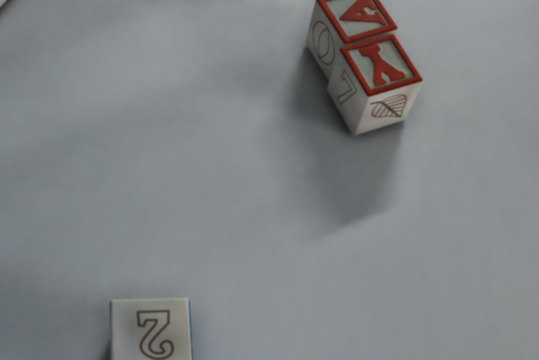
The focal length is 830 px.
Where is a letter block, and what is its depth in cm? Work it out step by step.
Location: (370, 92)
Endpoints: (330, 96), (416, 70)
Size in the image = √((416 − 330)² + (96 − 70)²) = 90 px
Actual size ≈ 4.4 cm
Distance = focal length × actual size / size in the image = 830 × 4.4 / 90 = 40.6 cm
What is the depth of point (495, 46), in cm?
43.7
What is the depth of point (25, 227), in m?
0.353
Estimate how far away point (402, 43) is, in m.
0.428
